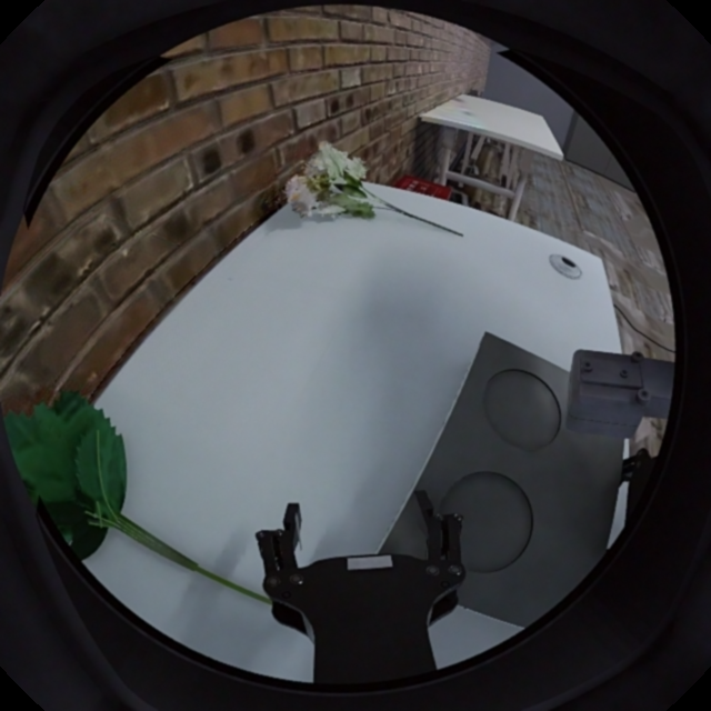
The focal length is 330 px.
L/R offset from the fingertips to the green artificial leaf sprig seen at (80, 467) (meters; use signs: + is right): -0.232
finger-to-point (500, 510) gap (meters): 0.113
point (534, 368) left-right relation to gripper: right
